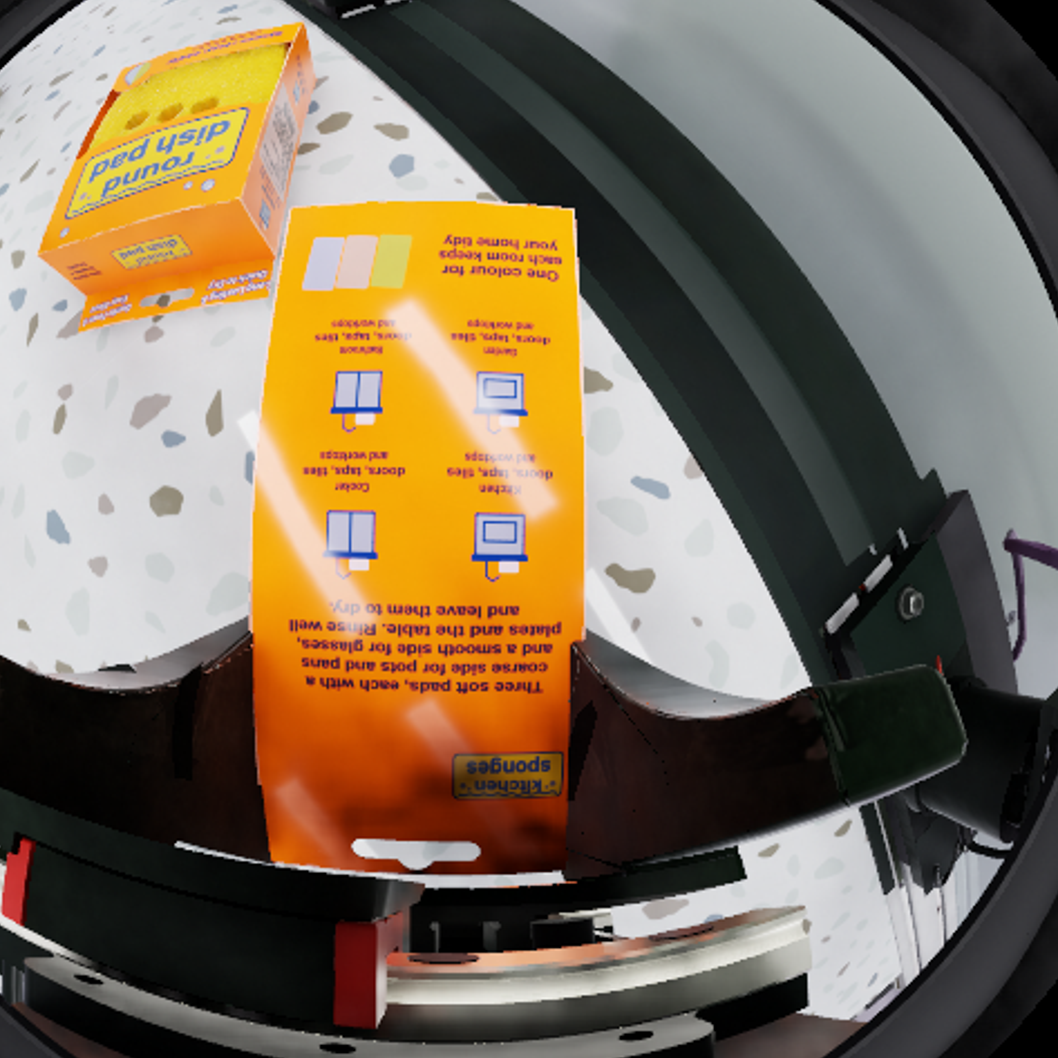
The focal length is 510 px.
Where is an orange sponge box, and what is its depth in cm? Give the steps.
Pixel: (421, 361)
Endpoints: (250, 539), (585, 539)
Span in the image = 585 - 250 = 335 px
Real span ~ 7.0 cm
Distance = focal length * real span / span in the image = 510 * 7.0 / 335 = 10.7 cm
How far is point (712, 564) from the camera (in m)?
0.178
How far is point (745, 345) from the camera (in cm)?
18.0
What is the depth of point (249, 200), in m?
0.141
